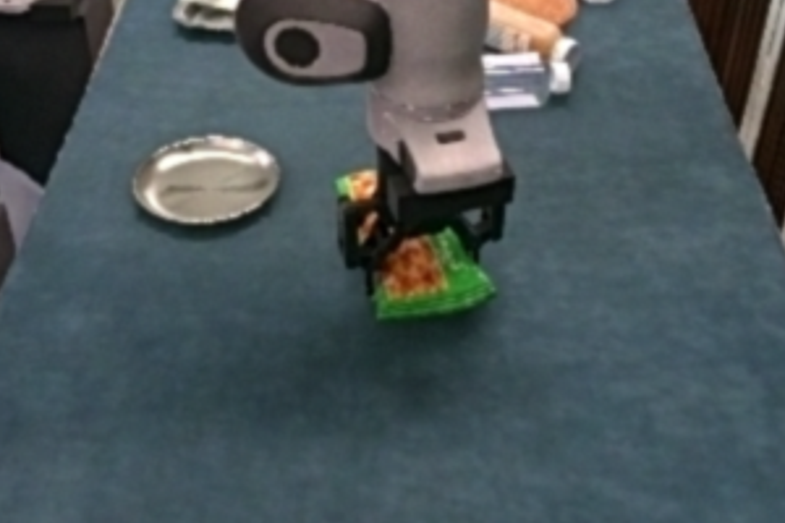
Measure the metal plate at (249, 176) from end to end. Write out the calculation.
Real size ≈ 13.4 cm
Opposite edges: (134, 181), (276, 181)
Apparent size = 276 − 134 = 142 px
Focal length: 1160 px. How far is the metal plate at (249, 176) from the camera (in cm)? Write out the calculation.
Distance = focal length × real size ÷ apparent size = 1160 × 13.4 ÷ 142 = 109.5 cm
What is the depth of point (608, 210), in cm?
111.9
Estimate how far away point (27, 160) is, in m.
1.50
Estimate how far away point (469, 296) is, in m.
0.96
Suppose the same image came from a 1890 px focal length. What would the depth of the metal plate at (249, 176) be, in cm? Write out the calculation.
Distance = focal length × real size ÷ apparent size = 1890 × 13.4 ÷ 142 = 178.4 cm
